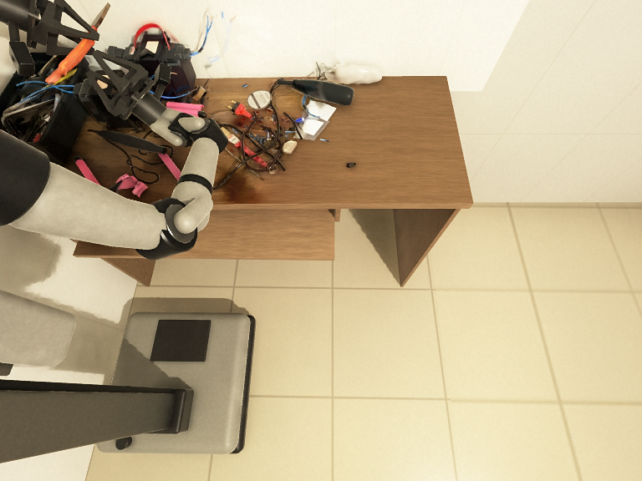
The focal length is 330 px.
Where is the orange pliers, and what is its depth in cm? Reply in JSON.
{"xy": [82, 48], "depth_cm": 62.3}
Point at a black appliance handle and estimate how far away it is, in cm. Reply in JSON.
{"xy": [303, 85], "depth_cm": 95.1}
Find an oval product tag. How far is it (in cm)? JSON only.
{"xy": [264, 98], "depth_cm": 97.1}
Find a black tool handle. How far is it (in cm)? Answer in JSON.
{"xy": [145, 144], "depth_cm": 86.0}
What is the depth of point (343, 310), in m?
1.463
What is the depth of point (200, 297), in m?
1.489
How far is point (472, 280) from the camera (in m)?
1.520
